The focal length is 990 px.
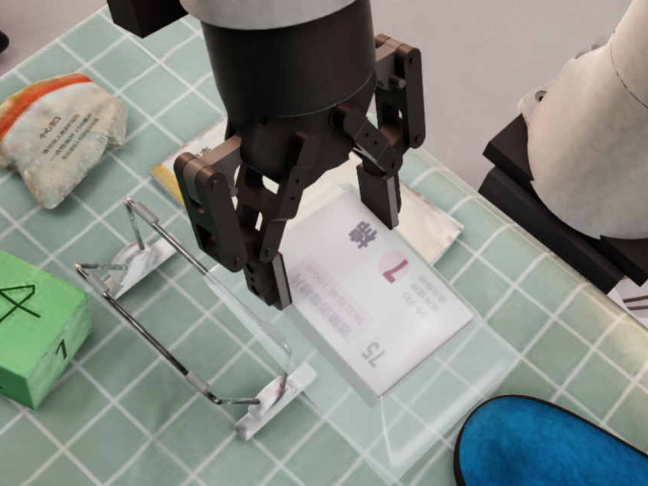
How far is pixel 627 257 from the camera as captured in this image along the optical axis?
796 millimetres

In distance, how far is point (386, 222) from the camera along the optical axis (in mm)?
540

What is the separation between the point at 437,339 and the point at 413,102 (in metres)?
0.12

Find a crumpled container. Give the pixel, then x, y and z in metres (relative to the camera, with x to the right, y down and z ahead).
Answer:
(77, 115), at (-0.193, -0.100, 0.766)

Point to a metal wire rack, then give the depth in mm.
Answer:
[260,414], 669 mm

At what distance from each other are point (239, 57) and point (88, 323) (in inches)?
13.30

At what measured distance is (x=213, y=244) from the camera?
1.545ft

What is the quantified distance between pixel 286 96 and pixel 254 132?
0.093 ft

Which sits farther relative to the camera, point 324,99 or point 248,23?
point 324,99

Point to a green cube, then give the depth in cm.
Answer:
[1, 320], 63.7 cm

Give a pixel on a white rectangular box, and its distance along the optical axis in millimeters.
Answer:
[343,277], 524 millimeters

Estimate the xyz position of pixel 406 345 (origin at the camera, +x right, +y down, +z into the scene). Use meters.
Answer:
(0.043, 0.053, 0.509)

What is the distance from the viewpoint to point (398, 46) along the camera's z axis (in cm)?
48.9

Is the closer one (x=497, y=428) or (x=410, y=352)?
(x=410, y=352)

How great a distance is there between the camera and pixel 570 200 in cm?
79.6

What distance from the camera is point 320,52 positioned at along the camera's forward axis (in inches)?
16.11

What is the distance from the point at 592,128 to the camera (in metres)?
0.75

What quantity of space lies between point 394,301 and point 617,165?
307 mm

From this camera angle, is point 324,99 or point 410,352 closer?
point 324,99

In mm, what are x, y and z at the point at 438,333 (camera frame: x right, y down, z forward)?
(60, 47, 515)

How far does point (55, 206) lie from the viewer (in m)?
0.74
